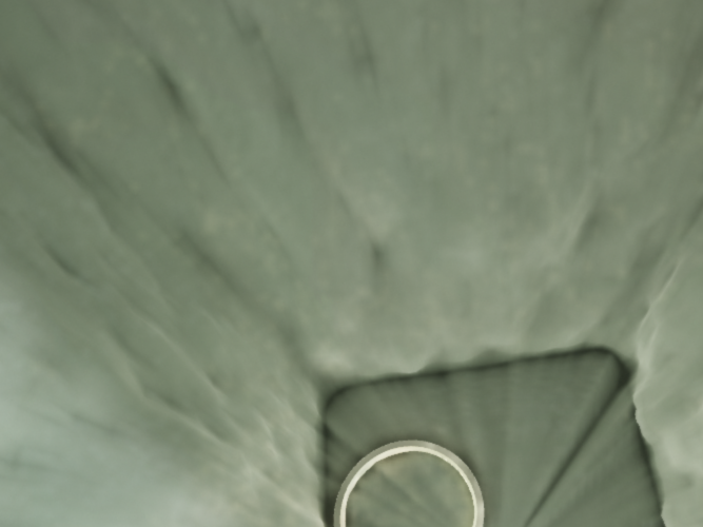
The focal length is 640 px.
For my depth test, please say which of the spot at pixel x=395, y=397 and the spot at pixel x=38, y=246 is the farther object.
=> the spot at pixel x=395, y=397
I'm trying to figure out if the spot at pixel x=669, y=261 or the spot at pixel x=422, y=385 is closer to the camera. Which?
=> the spot at pixel x=669, y=261
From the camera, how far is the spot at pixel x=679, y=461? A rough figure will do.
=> approximately 31 cm
